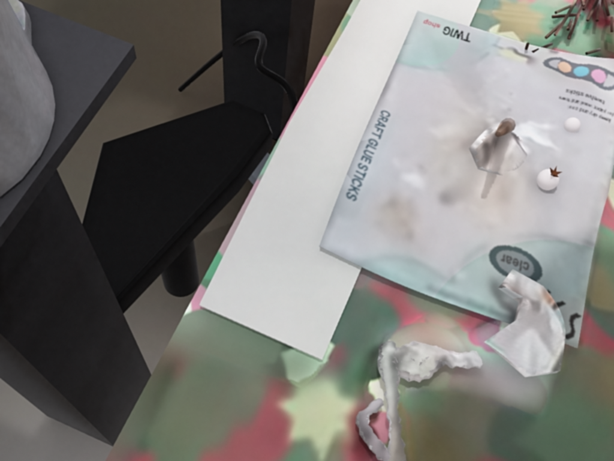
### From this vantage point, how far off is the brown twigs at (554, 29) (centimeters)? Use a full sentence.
The brown twigs at (554, 29) sit 45.5 centimeters from the camera.

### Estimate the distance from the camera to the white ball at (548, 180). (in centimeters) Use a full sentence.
The camera's distance to the white ball at (548, 180) comes out to 39.0 centimeters.

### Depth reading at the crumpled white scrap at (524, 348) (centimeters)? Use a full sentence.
The crumpled white scrap at (524, 348) is at a depth of 34.7 centimeters.

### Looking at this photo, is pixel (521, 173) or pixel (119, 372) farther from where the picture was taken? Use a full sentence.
Comparing pixel (521, 173) with pixel (119, 372), the object at greater depth is pixel (119, 372).

